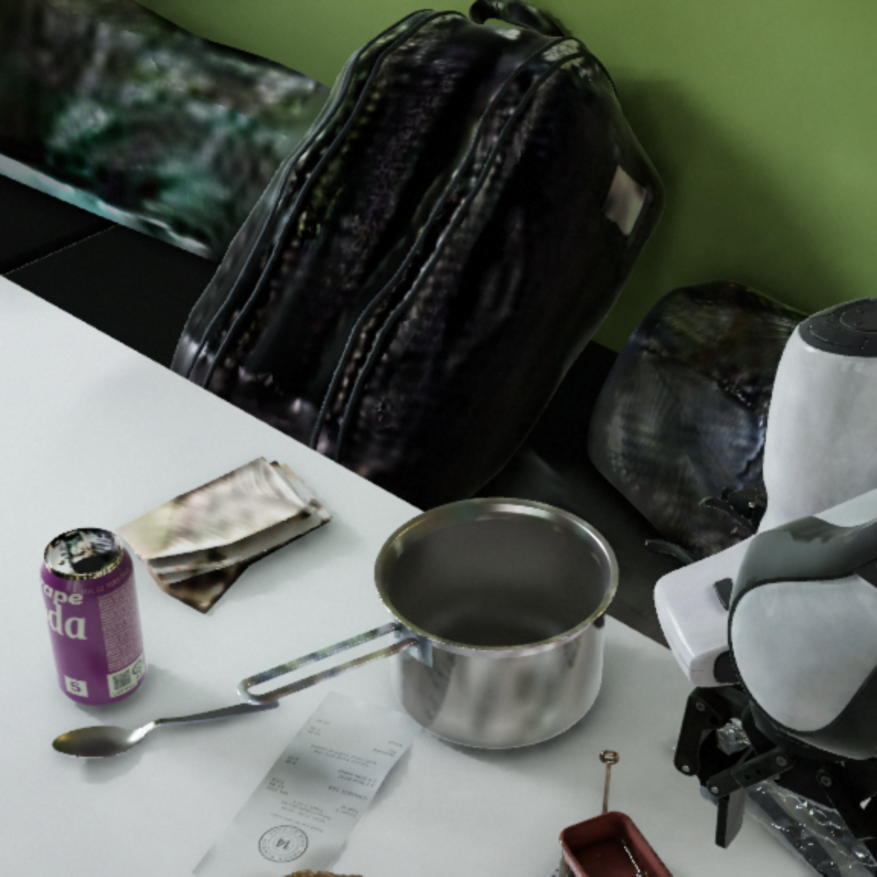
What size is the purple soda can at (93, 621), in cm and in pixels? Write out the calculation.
Physical size ~ 13.0 cm
Edges: (80, 528), (105, 704)
Size in pixels = sqrt((105 - 80)**2 + (704 - 528)**2) = 178 px
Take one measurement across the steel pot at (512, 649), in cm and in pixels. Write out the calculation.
Physical size ~ 16.3 cm
Edges: (412, 718), (453, 502)
Size in pixels = sqrt((453 - 412)**2 + (718 - 502)**2) = 220 px
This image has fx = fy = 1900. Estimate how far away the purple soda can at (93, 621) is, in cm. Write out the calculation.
Depth = focal length * physical size / size in pixels = 1900 * 13.0 / 178 = 138.8 cm
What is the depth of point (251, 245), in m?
1.874
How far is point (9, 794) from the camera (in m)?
1.309
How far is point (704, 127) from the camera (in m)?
1.967
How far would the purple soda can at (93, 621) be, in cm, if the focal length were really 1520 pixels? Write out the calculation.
Depth = focal length * physical size / size in pixels = 1520 * 13.0 / 178 = 111.0 cm
